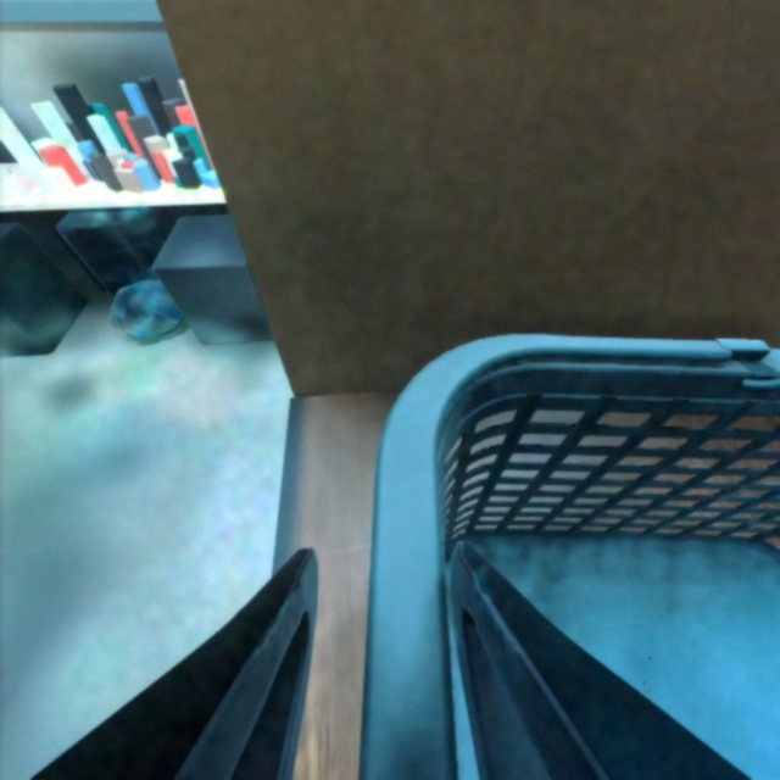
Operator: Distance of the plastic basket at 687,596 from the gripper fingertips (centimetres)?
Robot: approx. 38.5 centimetres
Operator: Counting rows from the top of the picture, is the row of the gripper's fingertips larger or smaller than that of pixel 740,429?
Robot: larger
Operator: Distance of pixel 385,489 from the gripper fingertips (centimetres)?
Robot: approx. 2.4 centimetres
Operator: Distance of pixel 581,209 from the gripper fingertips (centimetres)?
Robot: approx. 31.3 centimetres
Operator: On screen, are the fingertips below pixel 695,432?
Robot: yes
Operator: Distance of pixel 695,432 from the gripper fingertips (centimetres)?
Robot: approx. 19.7 centimetres
